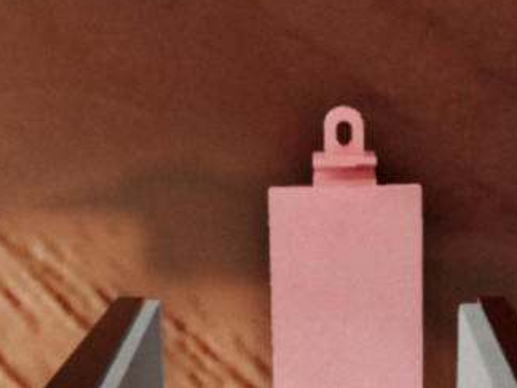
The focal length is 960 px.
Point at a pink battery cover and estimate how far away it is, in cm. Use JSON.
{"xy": [347, 318], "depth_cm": 16.1}
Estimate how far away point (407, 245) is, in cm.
15.9
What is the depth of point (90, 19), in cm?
16.5
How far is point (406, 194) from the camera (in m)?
0.158
